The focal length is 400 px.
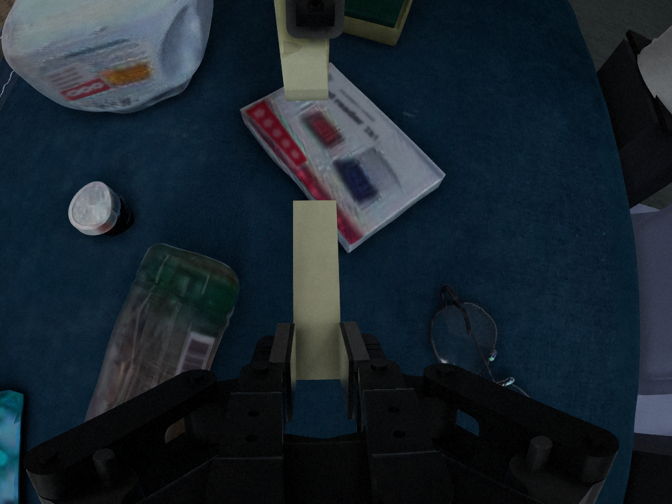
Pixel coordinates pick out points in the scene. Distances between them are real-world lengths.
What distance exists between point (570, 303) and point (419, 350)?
0.13 m

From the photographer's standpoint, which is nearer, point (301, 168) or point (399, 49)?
point (301, 168)

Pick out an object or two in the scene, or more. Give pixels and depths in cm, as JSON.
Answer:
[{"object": "clear bottle", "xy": [1, 80], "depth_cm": 27.0}, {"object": "large white plastic container", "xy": [95, 40], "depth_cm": 19.9}]

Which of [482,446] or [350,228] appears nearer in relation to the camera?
[482,446]

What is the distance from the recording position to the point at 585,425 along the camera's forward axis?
73 millimetres

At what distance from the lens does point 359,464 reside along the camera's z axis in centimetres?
7.1

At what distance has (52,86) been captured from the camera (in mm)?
227

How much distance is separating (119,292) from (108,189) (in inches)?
2.90

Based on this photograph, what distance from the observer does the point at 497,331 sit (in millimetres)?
259

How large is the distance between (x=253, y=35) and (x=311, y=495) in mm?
370

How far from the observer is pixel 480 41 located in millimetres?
345

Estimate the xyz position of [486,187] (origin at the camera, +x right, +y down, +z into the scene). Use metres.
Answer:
(0.119, -0.050, 0.295)

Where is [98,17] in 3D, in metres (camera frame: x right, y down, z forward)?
(-0.147, -0.148, 0.187)

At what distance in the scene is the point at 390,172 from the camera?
26.7 cm

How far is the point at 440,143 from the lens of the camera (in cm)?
30.4

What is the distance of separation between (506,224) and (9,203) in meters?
0.42

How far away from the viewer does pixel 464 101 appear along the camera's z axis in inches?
12.55

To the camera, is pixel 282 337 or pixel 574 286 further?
pixel 574 286
